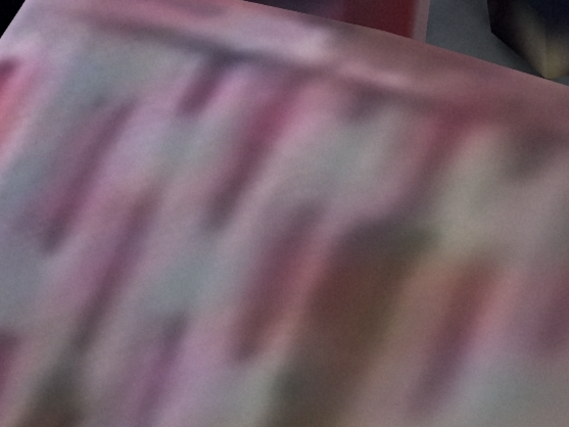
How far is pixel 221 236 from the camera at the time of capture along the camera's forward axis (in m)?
1.55

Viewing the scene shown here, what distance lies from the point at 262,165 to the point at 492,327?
0.426 ft

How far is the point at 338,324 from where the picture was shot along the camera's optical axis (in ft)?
4.98

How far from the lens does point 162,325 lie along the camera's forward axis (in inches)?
59.72

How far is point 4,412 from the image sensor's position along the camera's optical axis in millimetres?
1490

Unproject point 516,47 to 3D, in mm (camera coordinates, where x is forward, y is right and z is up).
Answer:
(2173, 139, 100)

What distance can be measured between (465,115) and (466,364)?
137mm

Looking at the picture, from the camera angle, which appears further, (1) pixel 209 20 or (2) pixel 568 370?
(1) pixel 209 20

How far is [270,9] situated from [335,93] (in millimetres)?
57

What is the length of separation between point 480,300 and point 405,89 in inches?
4.82

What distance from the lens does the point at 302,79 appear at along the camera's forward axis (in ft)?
5.27

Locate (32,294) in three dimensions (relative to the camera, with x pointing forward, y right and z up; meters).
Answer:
(1.527, -0.107, -0.034)

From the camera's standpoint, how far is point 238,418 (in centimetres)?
148.7

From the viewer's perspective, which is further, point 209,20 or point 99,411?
point 209,20

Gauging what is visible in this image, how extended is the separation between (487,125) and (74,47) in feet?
0.62

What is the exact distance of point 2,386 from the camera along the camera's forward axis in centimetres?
149.8

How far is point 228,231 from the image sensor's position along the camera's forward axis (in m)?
1.55

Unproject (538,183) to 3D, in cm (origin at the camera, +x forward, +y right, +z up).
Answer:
(157.1, 11.1, 1.3)

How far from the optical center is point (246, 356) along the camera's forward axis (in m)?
1.51

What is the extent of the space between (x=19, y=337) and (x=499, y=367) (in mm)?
201
